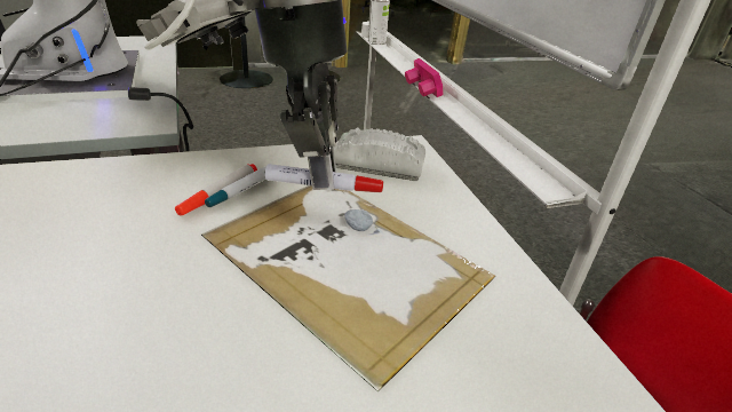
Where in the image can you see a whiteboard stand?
[570,191]

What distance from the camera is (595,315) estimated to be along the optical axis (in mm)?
602

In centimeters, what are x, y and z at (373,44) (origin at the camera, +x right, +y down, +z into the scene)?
(2.6, -56.8, 159.7)

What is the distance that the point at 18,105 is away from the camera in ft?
2.552

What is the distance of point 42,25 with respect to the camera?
80.0 cm

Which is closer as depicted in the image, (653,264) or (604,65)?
(653,264)

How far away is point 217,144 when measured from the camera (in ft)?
7.532

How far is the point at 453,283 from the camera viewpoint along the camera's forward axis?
514mm

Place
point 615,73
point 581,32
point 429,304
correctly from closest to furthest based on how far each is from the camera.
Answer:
1. point 429,304
2. point 615,73
3. point 581,32

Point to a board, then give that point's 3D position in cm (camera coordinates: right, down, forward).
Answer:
(325, 274), at (-4.6, 7.6, 51.1)

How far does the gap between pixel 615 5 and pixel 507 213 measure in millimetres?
1340

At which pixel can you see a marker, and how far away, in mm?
(289, 175), 463 mm

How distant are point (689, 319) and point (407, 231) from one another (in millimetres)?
333

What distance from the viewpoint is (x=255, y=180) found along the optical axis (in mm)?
647

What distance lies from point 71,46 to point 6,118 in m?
0.177

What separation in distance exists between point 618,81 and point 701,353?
40.1 cm

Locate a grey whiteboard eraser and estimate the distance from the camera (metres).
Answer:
(373, 145), 0.679 metres

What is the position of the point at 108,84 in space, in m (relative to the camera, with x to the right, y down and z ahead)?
(-0.482, -0.228, 0.850)

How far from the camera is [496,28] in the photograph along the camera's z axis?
97.6 cm

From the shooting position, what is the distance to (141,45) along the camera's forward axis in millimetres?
1108

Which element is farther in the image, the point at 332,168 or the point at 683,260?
the point at 683,260
